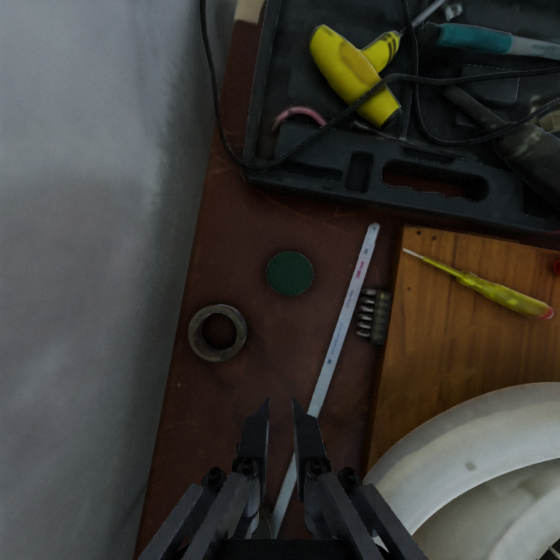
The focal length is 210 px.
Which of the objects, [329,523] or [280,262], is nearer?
[329,523]

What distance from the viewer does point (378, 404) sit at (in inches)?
7.12

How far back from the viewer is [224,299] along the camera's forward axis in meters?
0.197

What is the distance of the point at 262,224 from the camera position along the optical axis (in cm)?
20.1

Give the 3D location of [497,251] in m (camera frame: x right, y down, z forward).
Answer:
(0.199, -0.026, 0.189)

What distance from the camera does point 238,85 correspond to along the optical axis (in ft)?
0.687

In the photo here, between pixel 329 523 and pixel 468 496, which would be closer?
pixel 329 523

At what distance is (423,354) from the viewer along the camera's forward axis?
0.601 ft

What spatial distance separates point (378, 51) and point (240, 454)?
0.957 ft

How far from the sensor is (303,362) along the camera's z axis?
0.634 feet

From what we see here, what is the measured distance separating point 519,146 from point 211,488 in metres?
0.314

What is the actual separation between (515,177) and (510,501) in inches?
9.34

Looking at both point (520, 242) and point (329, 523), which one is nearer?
point (329, 523)

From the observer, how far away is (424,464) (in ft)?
0.397

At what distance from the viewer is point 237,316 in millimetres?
179

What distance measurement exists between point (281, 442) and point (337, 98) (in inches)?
12.54

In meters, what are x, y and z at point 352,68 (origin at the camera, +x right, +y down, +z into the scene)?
(0.058, -0.169, 0.164)
